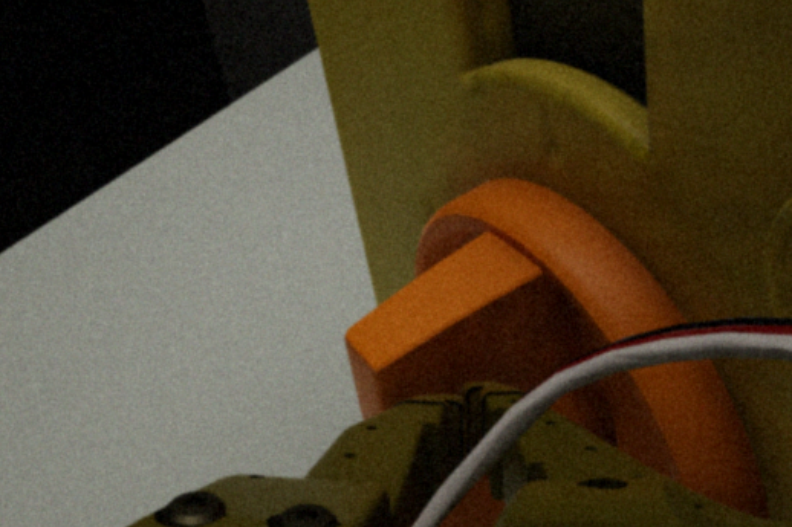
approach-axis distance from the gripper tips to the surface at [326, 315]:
36.1cm
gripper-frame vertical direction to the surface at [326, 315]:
down
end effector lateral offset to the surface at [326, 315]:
left: 1.7cm
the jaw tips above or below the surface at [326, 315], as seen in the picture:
below
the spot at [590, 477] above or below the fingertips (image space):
below
